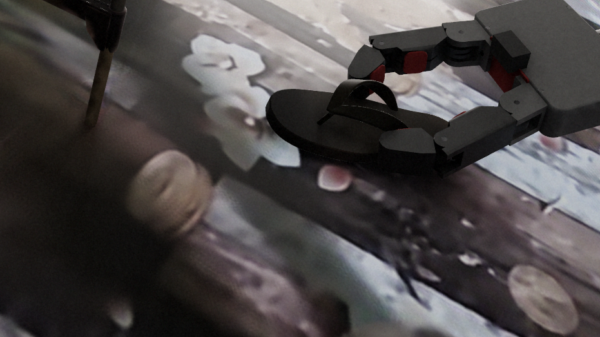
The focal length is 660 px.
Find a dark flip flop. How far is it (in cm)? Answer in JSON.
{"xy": [293, 115], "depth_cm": 69.6}
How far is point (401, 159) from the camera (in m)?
0.675
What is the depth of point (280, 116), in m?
0.687
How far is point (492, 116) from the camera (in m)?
0.685
